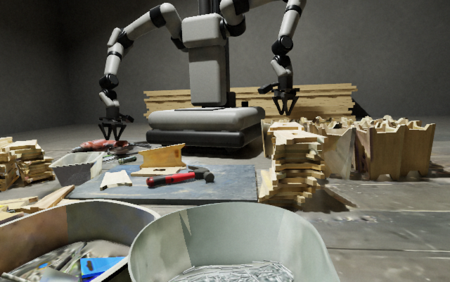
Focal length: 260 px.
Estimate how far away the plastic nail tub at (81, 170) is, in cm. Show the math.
Real size ≈ 16.6 cm
Edges: (57, 178), (104, 153)
Size in the image = sqrt((104 - 57)^2 + (178 - 153)^2) = 53 px
Distance = focal length * real size / size in the image = 260 * 16.6 / 53 = 81.4 cm
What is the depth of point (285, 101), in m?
0.942
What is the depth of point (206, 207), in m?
0.389
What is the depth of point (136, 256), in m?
0.277
